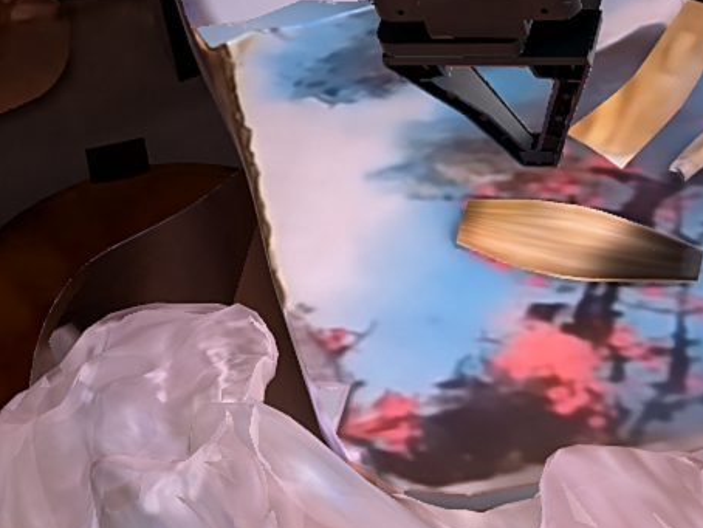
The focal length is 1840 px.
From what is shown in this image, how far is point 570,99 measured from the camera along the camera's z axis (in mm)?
601

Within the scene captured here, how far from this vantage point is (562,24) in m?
0.56

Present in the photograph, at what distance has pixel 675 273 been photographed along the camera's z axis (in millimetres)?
683

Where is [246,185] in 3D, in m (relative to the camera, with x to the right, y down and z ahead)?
(-0.042, -0.031, 0.743)

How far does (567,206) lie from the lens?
704 mm

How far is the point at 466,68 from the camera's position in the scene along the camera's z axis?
600 mm

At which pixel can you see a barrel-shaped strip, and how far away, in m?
(530, 234), 0.695 m

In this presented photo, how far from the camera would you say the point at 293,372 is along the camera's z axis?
2.264ft

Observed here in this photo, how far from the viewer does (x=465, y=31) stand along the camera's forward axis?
55.9cm

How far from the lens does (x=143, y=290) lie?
715 mm
